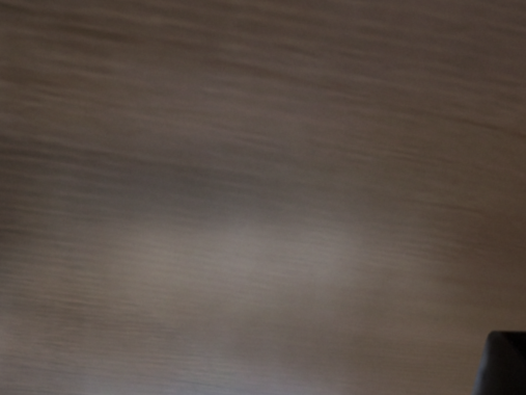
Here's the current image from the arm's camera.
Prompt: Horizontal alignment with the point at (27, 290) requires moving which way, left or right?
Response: left

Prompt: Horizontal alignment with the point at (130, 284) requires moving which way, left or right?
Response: left

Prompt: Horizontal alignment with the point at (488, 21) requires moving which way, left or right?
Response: right

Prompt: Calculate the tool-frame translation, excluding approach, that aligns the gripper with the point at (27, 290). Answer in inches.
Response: left 3.3 inches; down 2.4 inches

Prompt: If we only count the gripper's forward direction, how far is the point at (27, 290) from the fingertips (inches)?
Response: 3.4 inches

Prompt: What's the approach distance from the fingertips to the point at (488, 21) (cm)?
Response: 6.6 centimetres

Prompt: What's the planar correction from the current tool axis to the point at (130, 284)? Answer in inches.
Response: left 1.6 inches; down 2.3 inches

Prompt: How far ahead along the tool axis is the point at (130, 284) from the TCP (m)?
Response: 0.086 metres

